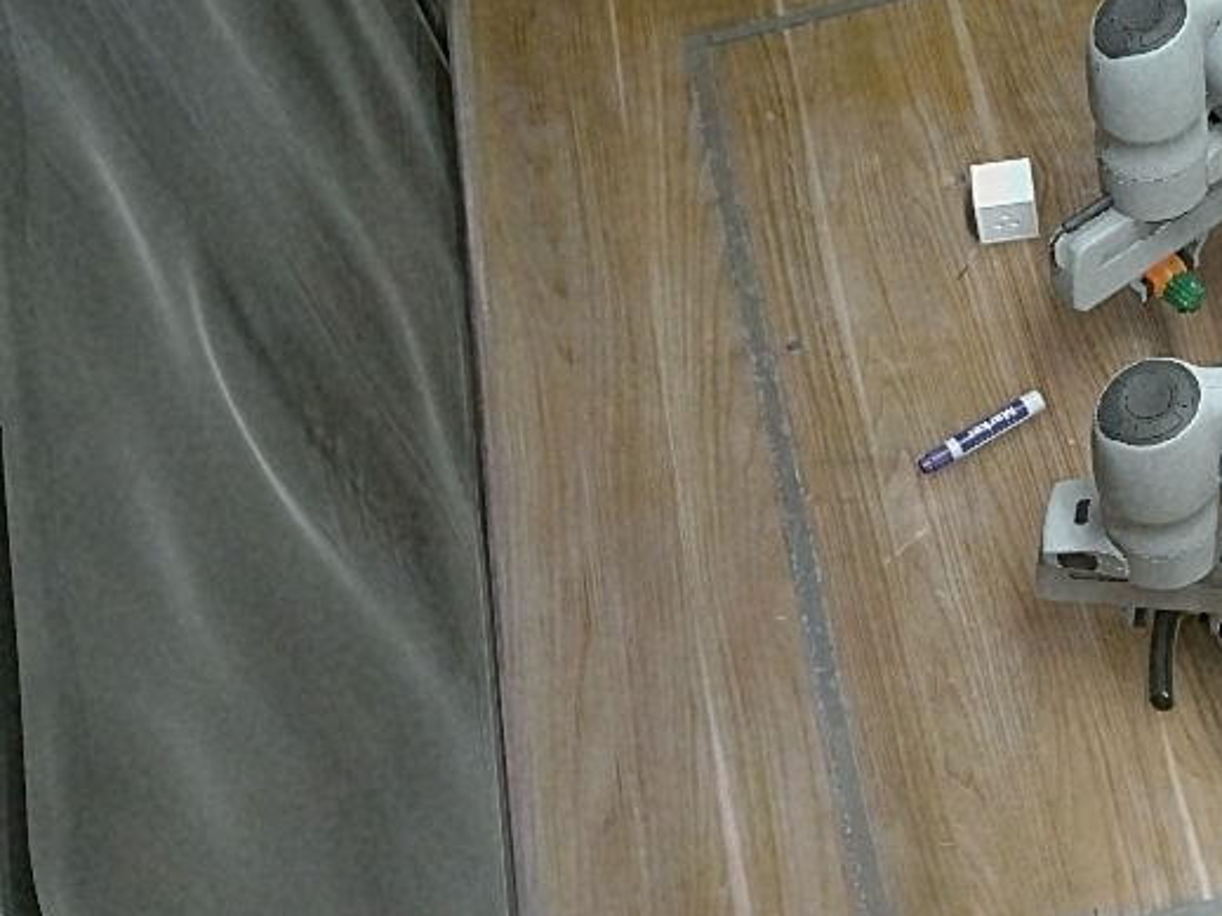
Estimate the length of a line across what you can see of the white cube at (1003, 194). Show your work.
True span: about 7.0 cm
Endpoints: (999, 162), (1009, 239)
Span in pixels = sqrt((1009 - 999)^2 + (239 - 162)^2) = 78 px
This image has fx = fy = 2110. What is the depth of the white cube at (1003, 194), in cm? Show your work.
Distance from the camera = focal length * true span / span in pixels = 2110 * 7.0 / 78 = 189.4 cm
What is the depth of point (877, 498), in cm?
179.8
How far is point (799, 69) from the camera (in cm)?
210.1
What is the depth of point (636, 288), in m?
1.971
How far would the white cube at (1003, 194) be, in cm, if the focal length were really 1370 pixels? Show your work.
Distance from the camera = focal length * true span / span in pixels = 1370 * 7.0 / 78 = 122.9 cm
